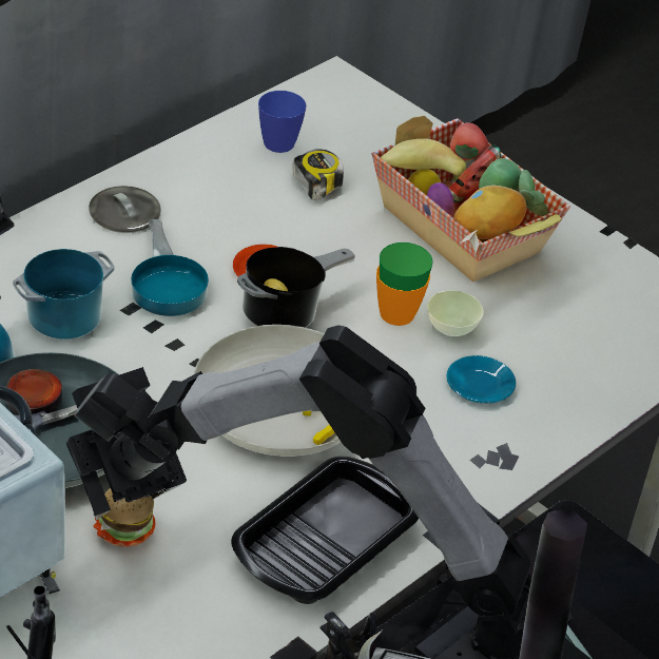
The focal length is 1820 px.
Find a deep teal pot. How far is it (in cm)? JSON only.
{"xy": [70, 292], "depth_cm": 267.7}
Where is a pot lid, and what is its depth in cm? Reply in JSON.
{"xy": [130, 216], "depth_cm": 280.0}
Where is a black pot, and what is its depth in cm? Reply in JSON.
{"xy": [268, 310], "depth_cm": 259.9}
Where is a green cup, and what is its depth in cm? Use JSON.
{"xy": [409, 275], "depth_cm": 267.1}
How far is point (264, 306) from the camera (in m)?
2.598
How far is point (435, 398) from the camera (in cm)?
256.7
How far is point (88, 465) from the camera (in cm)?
223.4
